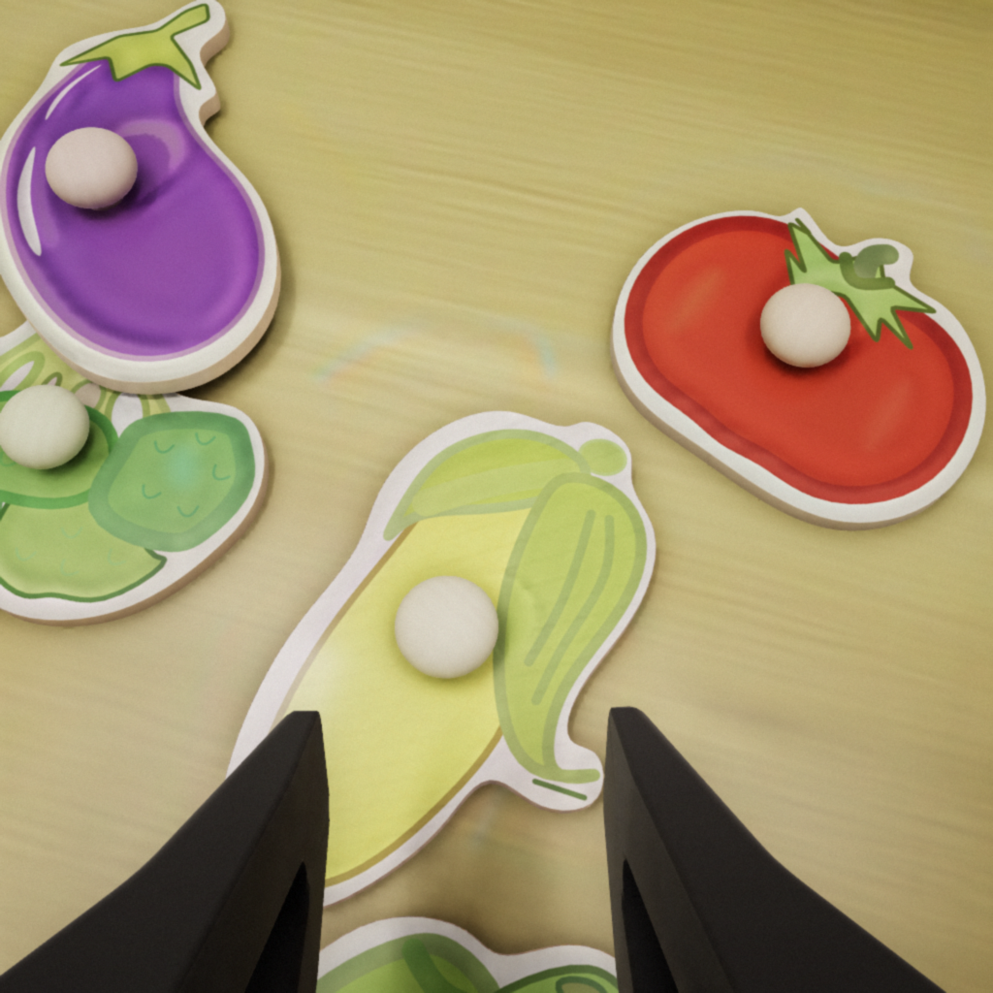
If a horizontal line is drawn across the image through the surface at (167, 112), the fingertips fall below it.
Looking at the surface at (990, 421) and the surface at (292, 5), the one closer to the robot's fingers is the surface at (990, 421).
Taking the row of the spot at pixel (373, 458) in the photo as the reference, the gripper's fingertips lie below it.
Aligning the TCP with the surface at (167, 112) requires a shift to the left.
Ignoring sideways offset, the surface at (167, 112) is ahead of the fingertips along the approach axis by 111 millimetres.
